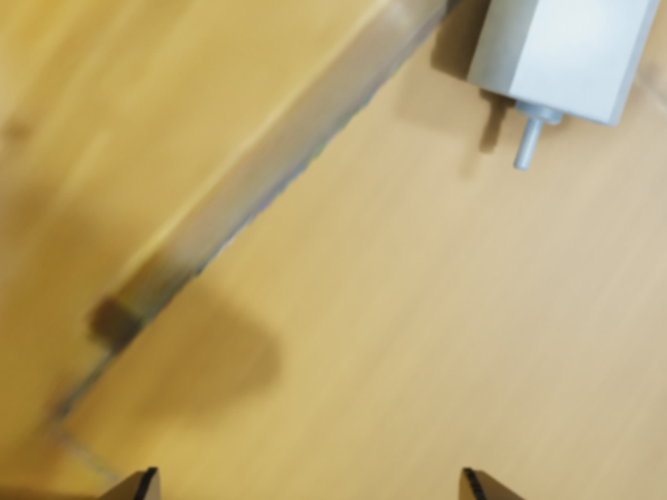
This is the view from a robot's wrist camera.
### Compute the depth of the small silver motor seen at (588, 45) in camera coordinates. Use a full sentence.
From the lens, the small silver motor seen at (588, 45) is about 0.189 metres away.

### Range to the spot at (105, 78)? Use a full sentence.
Seen from the camera, the spot at (105, 78) lies at a depth of 0.196 metres.

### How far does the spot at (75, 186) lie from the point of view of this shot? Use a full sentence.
From where the picture was taken, the spot at (75, 186) is about 0.198 metres away.

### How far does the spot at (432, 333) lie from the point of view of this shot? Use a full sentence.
The z-distance from the camera to the spot at (432, 333) is 0.209 metres.

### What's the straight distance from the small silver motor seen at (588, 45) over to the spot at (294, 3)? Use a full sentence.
Measured in 3D, the distance from the small silver motor seen at (588, 45) to the spot at (294, 3) is 0.038 metres.

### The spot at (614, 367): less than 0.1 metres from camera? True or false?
False

